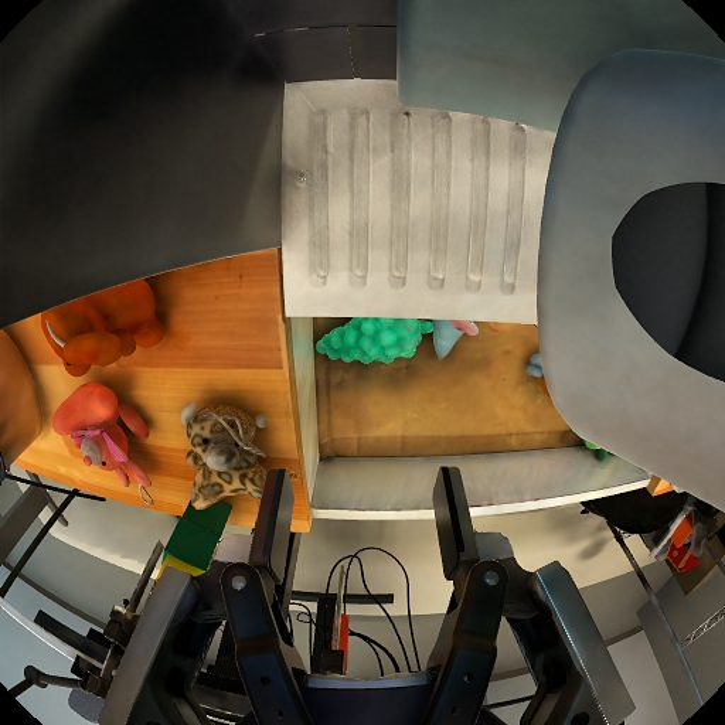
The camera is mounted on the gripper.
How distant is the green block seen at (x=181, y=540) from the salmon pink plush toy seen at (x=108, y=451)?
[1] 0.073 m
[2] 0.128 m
1

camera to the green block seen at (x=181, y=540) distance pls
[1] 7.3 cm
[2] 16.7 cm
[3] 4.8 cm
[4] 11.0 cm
2

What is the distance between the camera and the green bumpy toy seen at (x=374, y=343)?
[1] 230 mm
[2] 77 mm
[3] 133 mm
1

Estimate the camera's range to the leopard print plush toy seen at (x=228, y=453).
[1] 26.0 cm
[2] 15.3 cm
2

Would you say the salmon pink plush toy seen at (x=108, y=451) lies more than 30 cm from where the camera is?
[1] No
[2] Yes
1

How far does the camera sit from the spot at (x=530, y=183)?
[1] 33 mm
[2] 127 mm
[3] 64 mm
2

